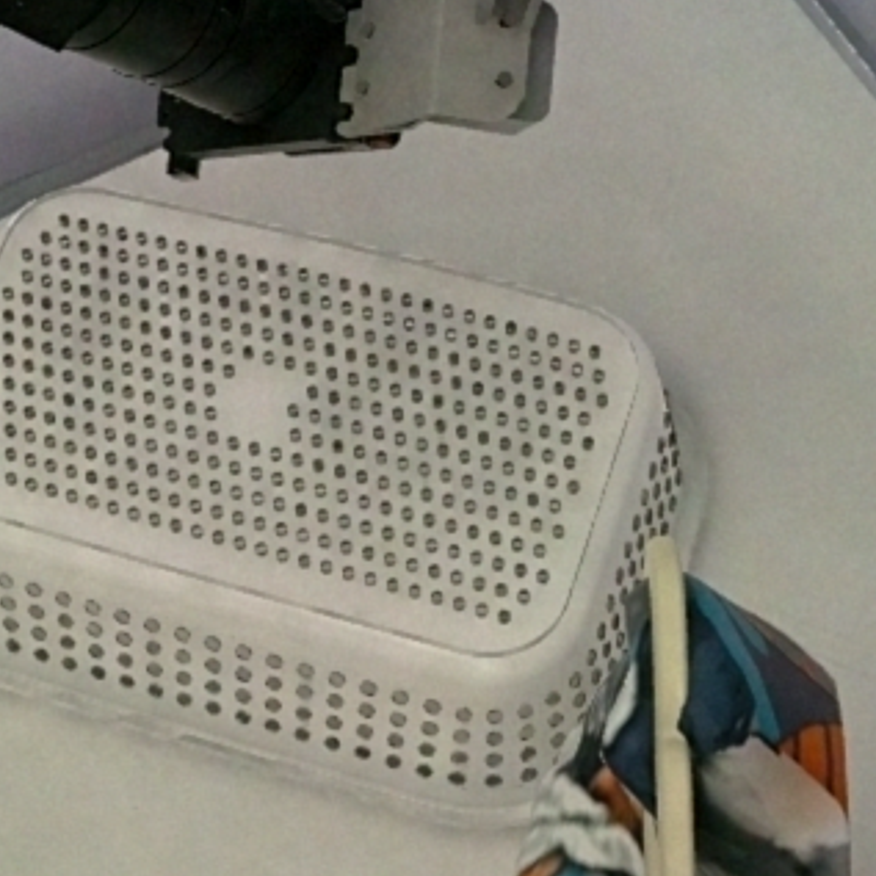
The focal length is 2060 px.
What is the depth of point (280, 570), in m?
0.845
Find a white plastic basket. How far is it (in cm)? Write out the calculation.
Location: (587, 570)
Edge pixels: (214, 754), (371, 246)
Size in pixels = sqrt((371 - 214)**2 + (754 - 246)**2) = 532 px
Actual size ~ 23.3 cm
Distance from the camera = focal length * actual size / size in pixels = 2060 * 23.3 / 532 = 90.2 cm
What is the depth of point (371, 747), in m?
0.869
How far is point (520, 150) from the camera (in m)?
1.032
